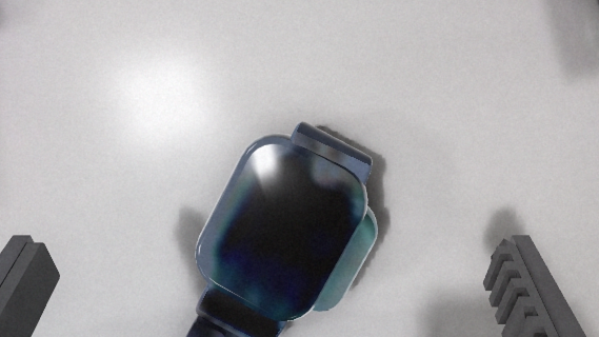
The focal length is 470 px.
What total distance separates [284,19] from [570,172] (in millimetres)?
103

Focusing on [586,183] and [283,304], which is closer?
[283,304]

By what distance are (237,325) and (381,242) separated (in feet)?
0.172

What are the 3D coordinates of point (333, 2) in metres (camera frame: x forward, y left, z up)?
(0.148, -0.011, 0.052)

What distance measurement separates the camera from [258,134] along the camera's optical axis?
152 mm

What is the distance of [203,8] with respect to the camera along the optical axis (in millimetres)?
149

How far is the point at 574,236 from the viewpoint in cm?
15.3

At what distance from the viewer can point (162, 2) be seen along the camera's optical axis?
0.149m

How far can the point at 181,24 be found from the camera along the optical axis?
149 millimetres

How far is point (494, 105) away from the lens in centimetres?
14.9

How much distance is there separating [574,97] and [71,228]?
0.551ft

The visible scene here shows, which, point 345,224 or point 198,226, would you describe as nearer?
point 345,224

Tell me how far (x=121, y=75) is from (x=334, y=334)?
0.110m

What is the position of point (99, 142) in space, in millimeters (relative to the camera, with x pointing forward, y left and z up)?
(153, 65, 8)

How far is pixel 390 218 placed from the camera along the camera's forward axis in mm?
153

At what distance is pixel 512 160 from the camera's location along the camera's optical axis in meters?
0.151

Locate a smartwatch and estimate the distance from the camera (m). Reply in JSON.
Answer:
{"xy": [317, 230], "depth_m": 0.127}
